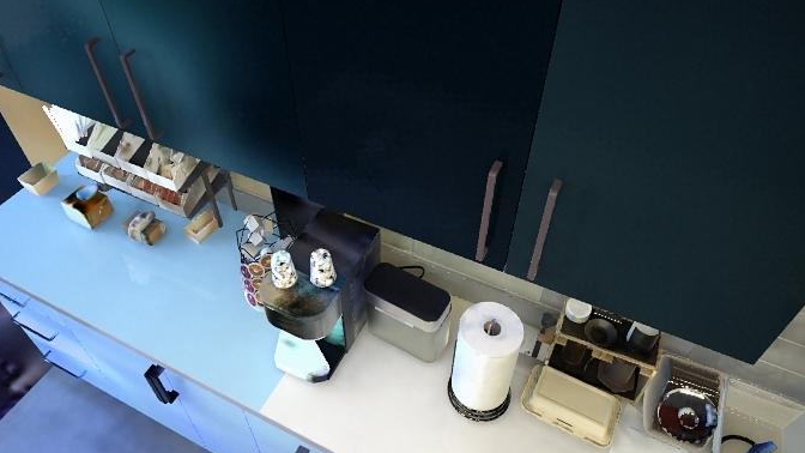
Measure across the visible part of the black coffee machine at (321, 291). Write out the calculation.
Actual span ~ 35.2 cm
Edges: (292, 335), (366, 224)
Span in the image = sqrt((366 - 292)**2 + (335 - 224)**2) = 133 px
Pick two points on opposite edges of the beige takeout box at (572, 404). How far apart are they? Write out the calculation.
Actual span ~ 13.2 cm
Edges: (561, 428), (583, 382)
Span in the image = sqrt((583 - 561)**2 + (428 - 382)**2) = 51 px
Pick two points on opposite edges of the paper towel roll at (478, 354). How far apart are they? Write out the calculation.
Actual span ~ 14.7 cm
Edges: (455, 351), (516, 360)
Span in the image = sqrt((516 - 455)**2 + (360 - 351)**2) = 62 px
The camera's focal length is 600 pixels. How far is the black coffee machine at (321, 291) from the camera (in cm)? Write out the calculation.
Distance from the camera = focal length * actual span / span in the image = 600 * 35.2 / 133 = 158.8 cm
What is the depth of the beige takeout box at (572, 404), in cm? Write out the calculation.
Distance from the camera = focal length * actual span / span in the image = 600 * 13.2 / 51 = 155.3 cm
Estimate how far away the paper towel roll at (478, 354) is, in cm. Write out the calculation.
Distance from the camera = focal length * actual span / span in the image = 600 * 14.7 / 62 = 142.3 cm
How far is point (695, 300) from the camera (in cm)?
99.1
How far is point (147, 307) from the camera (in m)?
1.84
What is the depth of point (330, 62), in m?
1.02
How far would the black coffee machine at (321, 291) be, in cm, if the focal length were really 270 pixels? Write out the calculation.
Distance from the camera = focal length * actual span / span in the image = 270 * 35.2 / 133 = 71.5 cm
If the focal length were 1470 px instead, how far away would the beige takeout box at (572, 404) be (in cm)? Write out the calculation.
Distance from the camera = focal length * actual span / span in the image = 1470 * 13.2 / 51 = 380.5 cm
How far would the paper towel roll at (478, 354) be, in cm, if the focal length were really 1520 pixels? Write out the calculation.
Distance from the camera = focal length * actual span / span in the image = 1520 * 14.7 / 62 = 360.4 cm
